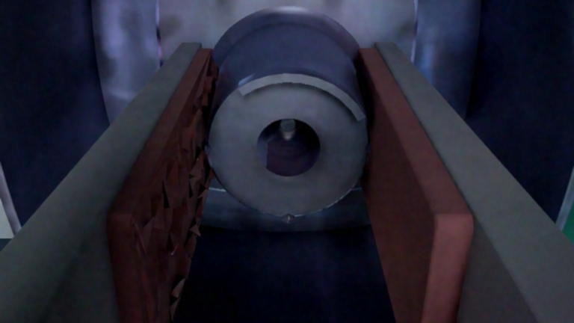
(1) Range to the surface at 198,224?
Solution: It's about 7.4 centimeters away.
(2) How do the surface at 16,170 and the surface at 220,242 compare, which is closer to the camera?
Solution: It's the surface at 16,170.
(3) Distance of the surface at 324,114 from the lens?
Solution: It's 7.5 centimeters away.
